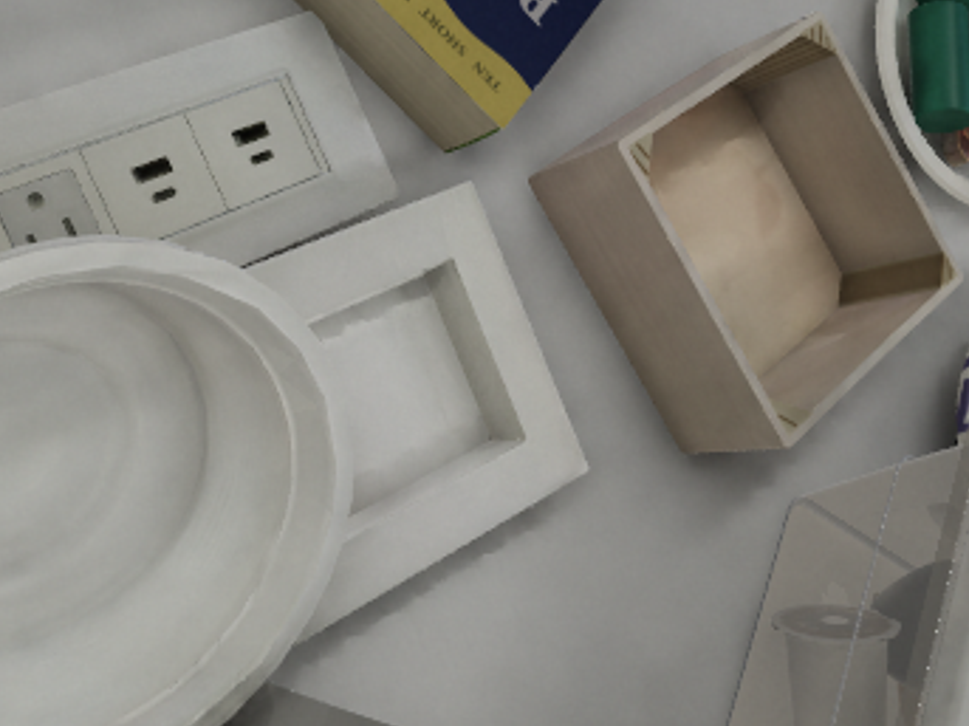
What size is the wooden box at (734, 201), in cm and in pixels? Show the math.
Actual size ≈ 13.8 cm
Edge pixels: (669, 87), (844, 394)
Apparent size = sqrt((844 - 669)^2 + (394 - 87)^2) = 353 px
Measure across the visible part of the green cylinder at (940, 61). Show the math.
Actual size ≈ 6.6 cm
Edge pixels: (937, 0), (944, 132)
Apparent size = sqrt((944 - 937)^2 + (132 - 0)^2) = 132 px
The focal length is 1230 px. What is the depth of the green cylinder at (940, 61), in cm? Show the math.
Distance from the camera = focal length * actual size / apparent size = 1230 * 6.6 / 132 = 61.5 cm
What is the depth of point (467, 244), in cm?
44.2
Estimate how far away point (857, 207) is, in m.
0.547
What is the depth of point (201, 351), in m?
0.357
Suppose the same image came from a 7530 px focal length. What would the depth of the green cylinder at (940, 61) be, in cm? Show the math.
Distance from the camera = focal length * actual size / apparent size = 7530 * 6.6 / 132 = 376.5 cm
